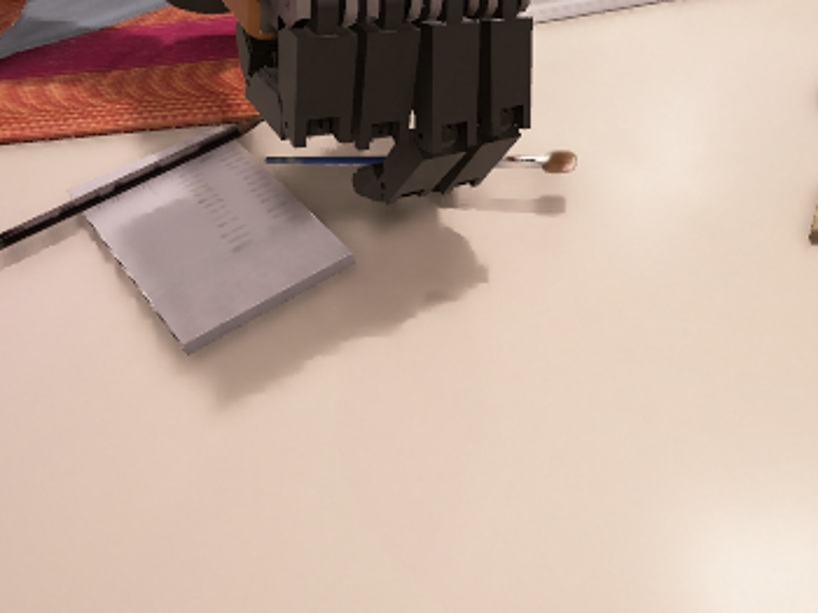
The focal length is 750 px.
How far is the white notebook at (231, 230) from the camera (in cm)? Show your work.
True span ≈ 9.8 cm
Edges: (135, 283), (293, 196)
Span in pixels = √((293 - 135)² + (283 - 196)²) = 180 px
Depth = focal length × true span / span in pixels = 750 × 9.8 / 180 = 40.8 cm
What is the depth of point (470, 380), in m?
0.353
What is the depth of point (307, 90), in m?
0.303
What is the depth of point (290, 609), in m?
0.279
